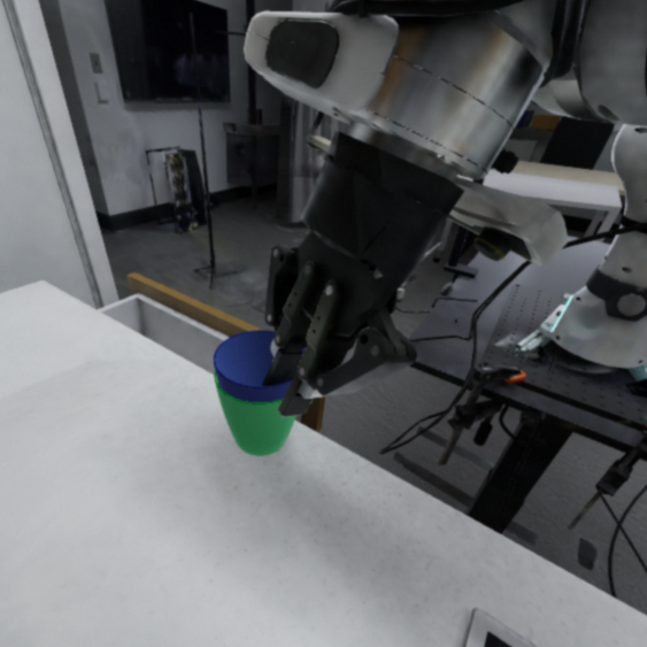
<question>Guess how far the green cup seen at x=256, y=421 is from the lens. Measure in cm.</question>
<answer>28.2 cm.</answer>
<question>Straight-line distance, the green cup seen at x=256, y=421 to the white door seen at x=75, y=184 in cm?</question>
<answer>61.7 cm.</answer>
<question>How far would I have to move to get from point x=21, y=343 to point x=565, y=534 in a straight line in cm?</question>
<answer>156.4 cm.</answer>
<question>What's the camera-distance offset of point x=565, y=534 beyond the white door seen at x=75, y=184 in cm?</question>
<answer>59.5 cm.</answer>
